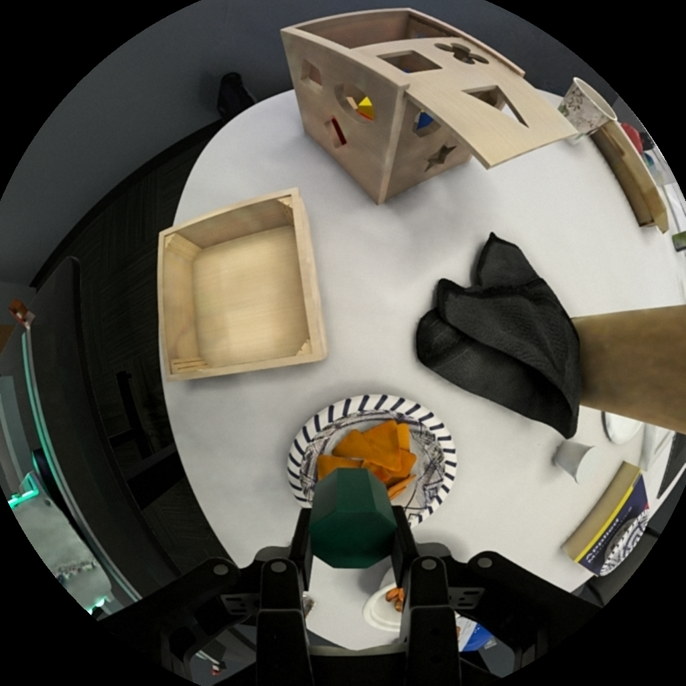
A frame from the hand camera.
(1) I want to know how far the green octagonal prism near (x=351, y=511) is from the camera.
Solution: Around 8.3cm.
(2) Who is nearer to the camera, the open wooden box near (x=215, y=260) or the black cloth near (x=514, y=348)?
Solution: The black cloth.
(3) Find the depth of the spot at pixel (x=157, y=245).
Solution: Around 103.3cm.
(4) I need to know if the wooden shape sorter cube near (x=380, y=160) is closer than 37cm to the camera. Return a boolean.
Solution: True
